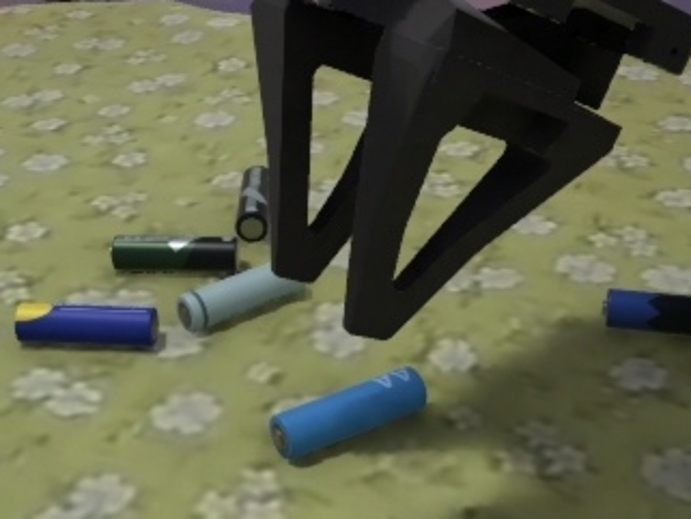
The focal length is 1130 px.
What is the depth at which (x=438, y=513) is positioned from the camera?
0.32 m

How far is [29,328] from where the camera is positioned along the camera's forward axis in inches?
15.28

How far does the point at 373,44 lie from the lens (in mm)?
306

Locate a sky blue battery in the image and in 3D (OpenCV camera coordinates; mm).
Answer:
[371, 405], at (7, 44, 346)

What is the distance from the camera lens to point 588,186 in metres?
0.51

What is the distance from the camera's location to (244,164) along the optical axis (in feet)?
1.76

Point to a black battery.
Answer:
(655,315)

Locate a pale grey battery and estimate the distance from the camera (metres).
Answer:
[207,313], 0.397 metres

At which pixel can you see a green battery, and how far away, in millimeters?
(181,248), 434 millimeters

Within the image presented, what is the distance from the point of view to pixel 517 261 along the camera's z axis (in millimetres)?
447

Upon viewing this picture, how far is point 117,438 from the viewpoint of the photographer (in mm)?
348

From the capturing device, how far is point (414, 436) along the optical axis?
351 mm

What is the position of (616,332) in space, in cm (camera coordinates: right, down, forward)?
(9.3, 2.5, 40.2)

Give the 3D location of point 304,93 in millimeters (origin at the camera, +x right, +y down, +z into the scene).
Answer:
(-11, -44, 298)
